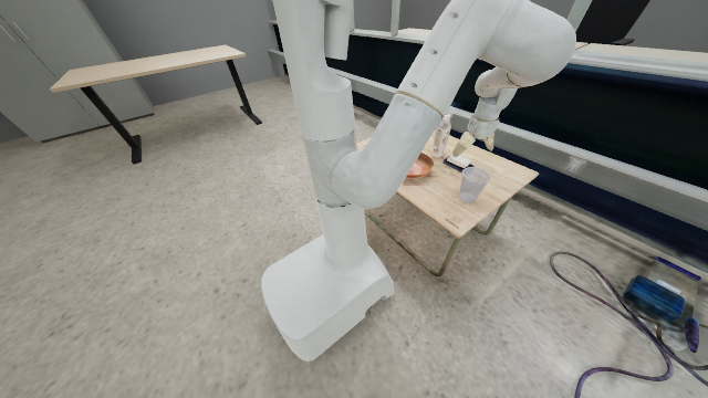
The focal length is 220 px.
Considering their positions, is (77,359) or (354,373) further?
(77,359)

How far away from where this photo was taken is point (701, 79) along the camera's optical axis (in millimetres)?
866

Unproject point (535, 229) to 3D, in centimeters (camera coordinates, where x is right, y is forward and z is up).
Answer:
(112.4, 135.9, -18.8)

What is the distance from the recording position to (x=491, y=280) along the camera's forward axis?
114.6 cm

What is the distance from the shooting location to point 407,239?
136.0cm

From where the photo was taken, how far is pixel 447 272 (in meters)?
1.19

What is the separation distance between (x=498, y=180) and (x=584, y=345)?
2.521ft

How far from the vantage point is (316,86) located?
0.45m

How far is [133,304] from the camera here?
1.16 metres

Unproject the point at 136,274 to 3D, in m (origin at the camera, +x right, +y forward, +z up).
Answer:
(-1.274, 1.289, -0.444)

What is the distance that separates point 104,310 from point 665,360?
2.55 meters

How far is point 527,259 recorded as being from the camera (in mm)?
1220

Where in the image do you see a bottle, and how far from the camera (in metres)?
[440,137], 1.104 metres

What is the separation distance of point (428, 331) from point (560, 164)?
116.2 centimetres

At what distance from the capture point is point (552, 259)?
1.20m

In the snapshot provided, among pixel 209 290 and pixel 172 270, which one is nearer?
pixel 209 290

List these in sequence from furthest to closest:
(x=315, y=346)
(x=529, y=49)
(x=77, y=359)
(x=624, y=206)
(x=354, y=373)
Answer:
(x=624, y=206), (x=77, y=359), (x=354, y=373), (x=315, y=346), (x=529, y=49)

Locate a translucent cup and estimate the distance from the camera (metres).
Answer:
[468,195], 0.896 metres

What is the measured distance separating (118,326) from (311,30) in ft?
5.21
